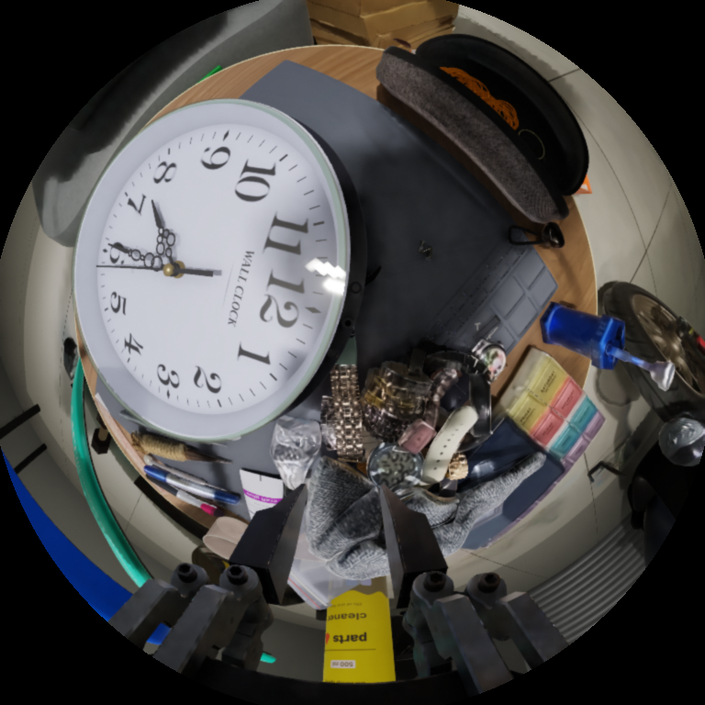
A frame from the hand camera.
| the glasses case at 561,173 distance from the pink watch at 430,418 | 23cm |
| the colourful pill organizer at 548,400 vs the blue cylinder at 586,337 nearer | the blue cylinder |
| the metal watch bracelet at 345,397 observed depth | 16cm |
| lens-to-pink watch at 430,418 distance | 15cm |
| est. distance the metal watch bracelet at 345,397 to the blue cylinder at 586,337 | 17cm |
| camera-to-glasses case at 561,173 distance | 12cm |
